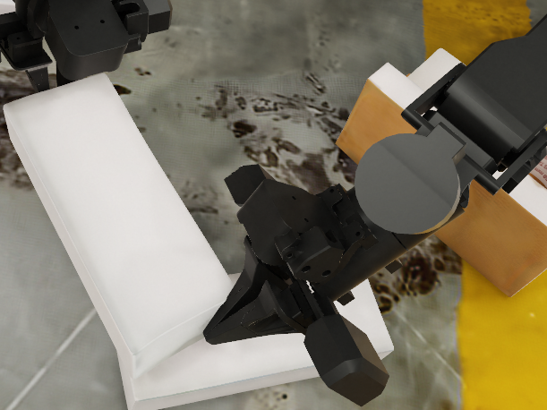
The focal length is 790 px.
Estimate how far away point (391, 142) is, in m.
0.448
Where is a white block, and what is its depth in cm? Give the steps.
Pixel: (92, 201)
Opposite edges: (57, 86), (189, 346)
Size in pixels = sqrt((189 - 57)^2 + (346 - 86)^2) = 292 px
Actual size ≈ 23.4 cm
Distance from the camera = focal length * actual size / size in pixels = 790 * 23.4 / 292 = 63.3 cm
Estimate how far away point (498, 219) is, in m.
0.702
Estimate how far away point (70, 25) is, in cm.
55.2
